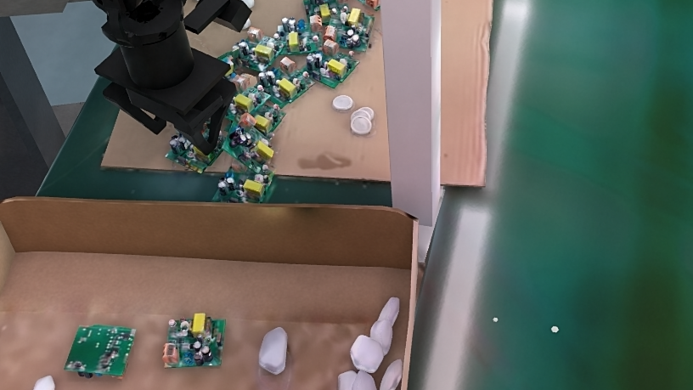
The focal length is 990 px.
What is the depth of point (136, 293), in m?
0.882
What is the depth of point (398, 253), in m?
0.884
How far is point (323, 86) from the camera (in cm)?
103.4
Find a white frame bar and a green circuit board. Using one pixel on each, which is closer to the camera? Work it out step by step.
White frame bar: pixel (408, 117), depth ≈ 80.6 cm
Green circuit board: pixel (256, 149), depth ≈ 95.1 cm
Depths: 80.6 < 95.1
Answer: white frame bar
